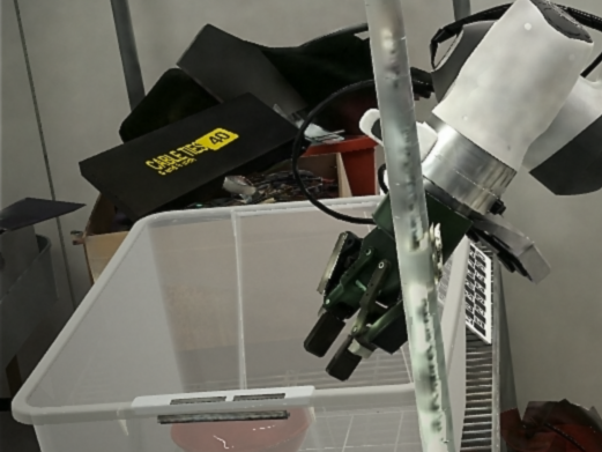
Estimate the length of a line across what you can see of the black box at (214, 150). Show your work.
Physical size ~ 25.6 cm
Edge pixels: (104, 196), (287, 120)
Apparent size = sqrt((287 - 104)**2 + (196 - 120)**2) = 198 px
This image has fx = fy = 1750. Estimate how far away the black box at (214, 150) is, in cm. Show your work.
Distance = focal length * physical size / apparent size = 1750 * 25.6 / 198 = 226.3 cm
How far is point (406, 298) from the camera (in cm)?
126.1
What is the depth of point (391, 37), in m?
1.19
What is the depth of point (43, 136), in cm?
273.4
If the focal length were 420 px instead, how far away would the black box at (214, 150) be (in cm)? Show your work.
Distance = focal length * physical size / apparent size = 420 * 25.6 / 198 = 54.3 cm
